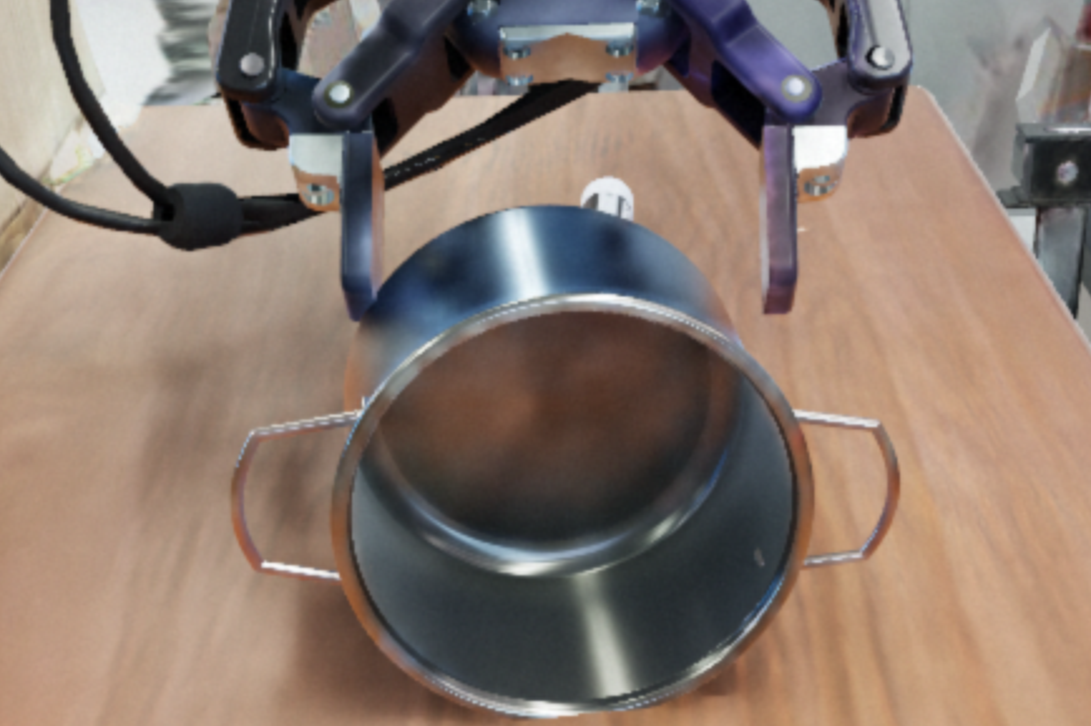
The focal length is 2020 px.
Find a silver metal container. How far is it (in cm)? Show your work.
Position in the image: (581, 423)
Edge pixels: (361, 319), (748, 650)
Span in the image = √((748 − 361)² + (650 − 319)²) = 509 px
Physical span ≈ 10.8 cm
Depth = focal length × physical span / span in the image = 2020 × 10.8 / 509 = 42.9 cm
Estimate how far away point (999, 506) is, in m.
0.507
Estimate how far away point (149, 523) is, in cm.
50.8
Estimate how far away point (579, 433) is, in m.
0.467
